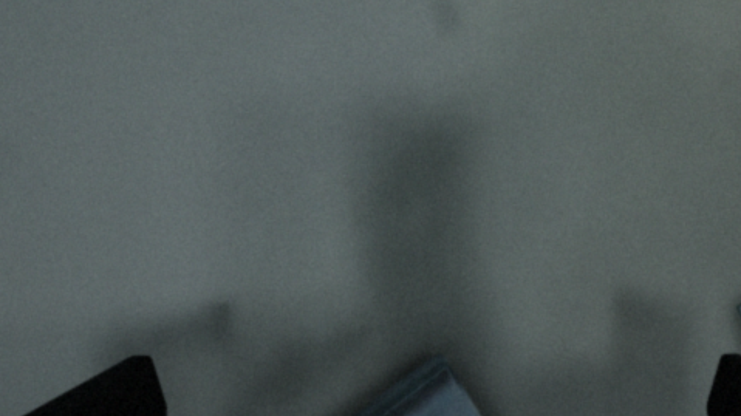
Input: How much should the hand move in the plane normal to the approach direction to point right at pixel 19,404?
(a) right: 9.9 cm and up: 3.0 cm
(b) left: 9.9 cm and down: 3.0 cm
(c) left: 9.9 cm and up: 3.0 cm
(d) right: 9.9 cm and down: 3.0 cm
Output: b
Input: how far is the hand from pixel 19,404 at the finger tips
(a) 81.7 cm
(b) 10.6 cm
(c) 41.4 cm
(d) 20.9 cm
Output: b
